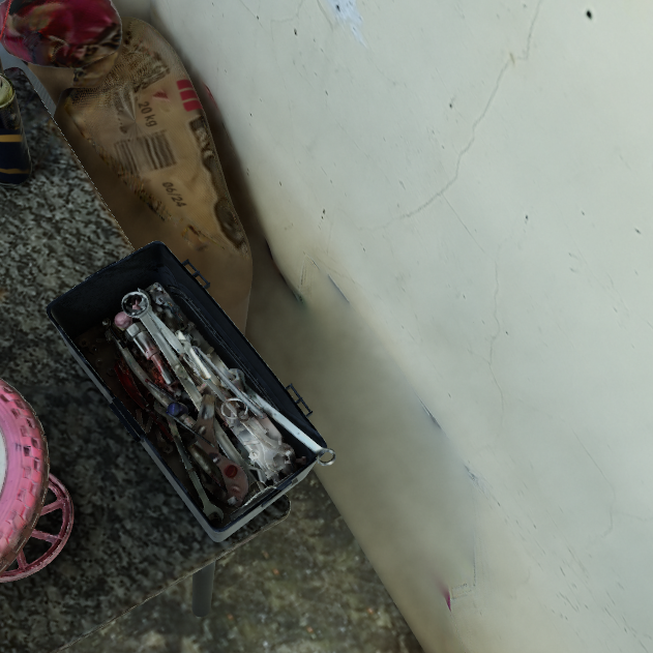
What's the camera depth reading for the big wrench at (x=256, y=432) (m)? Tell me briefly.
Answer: The big wrench at (x=256, y=432) sits 1.21 m from the camera.
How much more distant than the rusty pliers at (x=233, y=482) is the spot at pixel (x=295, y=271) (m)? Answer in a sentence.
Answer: Behind the rusty pliers at (x=233, y=482), at a greater camera distance, sits the spot at pixel (x=295, y=271), by 0.40 m.
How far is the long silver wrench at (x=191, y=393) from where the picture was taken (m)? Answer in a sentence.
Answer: Measured from the camera, the long silver wrench at (x=191, y=393) is 1.23 m away.
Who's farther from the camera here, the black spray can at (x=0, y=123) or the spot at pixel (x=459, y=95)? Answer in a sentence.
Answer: Of the pair the black spray can at (x=0, y=123) and the spot at pixel (x=459, y=95), the one farther out is the black spray can at (x=0, y=123).
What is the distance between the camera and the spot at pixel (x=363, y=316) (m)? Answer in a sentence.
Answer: The distance between the lens and the spot at pixel (x=363, y=316) is 1.42 m.
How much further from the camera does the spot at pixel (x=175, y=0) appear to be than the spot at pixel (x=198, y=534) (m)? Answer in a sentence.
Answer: From the viewpoint, the spot at pixel (x=175, y=0) is farther than the spot at pixel (x=198, y=534) by approximately 0.31 m.
